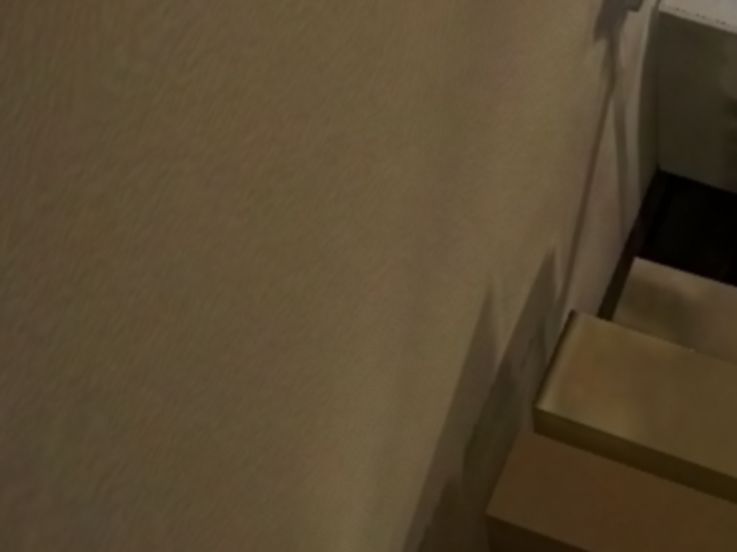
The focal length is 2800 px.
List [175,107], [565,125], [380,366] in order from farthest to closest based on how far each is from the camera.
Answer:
[565,125], [380,366], [175,107]

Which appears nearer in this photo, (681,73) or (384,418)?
(384,418)

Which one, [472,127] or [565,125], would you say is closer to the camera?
[472,127]

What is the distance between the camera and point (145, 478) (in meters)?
2.102

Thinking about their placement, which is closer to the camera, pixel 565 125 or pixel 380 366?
pixel 380 366

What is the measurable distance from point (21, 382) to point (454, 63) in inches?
36.59

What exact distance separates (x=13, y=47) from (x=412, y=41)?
2.925 ft

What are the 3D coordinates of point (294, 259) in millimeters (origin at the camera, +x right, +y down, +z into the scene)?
(-61, -13, 2300)

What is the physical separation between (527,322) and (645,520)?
0.379 m

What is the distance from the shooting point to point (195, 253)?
203.7cm

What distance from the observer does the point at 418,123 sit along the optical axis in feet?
8.381

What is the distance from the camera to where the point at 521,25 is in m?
2.831

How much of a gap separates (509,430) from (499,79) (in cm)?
82.6

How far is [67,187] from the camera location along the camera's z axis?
1738 millimetres

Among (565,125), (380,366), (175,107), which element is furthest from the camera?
(565,125)

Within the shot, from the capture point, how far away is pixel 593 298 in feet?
12.586

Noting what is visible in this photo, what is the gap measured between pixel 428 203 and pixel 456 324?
13.35 inches

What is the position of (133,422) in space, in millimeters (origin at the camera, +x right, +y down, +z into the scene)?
(-170, 106, 2028)

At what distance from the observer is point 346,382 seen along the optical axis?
103.02 inches

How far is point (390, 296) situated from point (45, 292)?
939 millimetres

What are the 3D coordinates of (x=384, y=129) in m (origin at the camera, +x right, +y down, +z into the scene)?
(0.014, -0.128, 2.443)

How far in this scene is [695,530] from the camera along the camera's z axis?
10.209 ft

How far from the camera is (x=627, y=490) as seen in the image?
3.138 meters
